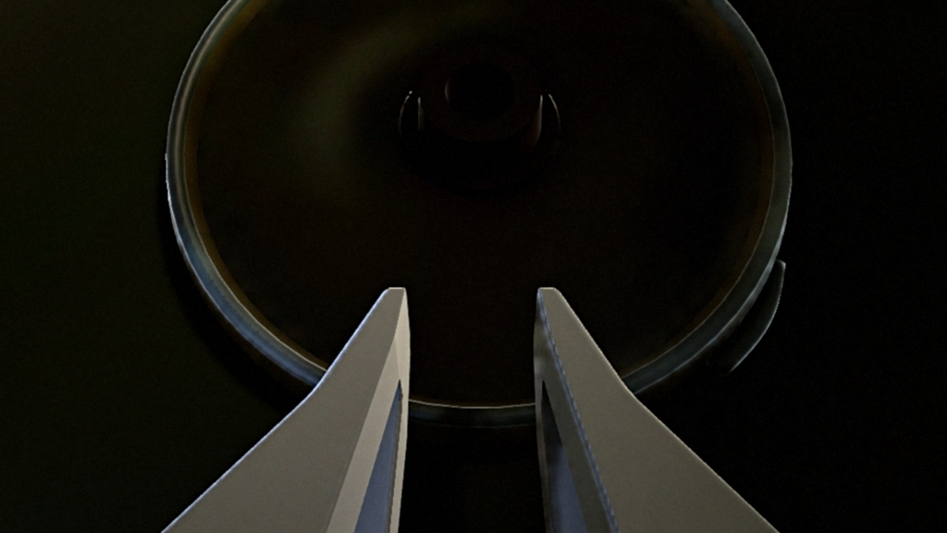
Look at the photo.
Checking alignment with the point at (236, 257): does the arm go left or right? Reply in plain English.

With respect to the fingers, the point at (236, 257) is located on the left.

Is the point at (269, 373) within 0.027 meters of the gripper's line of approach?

no

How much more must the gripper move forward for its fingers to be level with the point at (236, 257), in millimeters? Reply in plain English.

Moving straight along its axis, the tool tip reaches the level of the point at (236, 257) after 38 millimeters.

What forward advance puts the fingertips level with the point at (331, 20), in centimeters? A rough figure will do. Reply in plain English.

Only counting the approach direction, the point at (331, 20) is forward of the fingertip plane by 10 centimeters.

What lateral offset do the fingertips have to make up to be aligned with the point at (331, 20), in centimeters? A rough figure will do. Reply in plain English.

With respect to the gripper tips, the lateral displacement of the point at (331, 20) is 4 centimeters to the left.

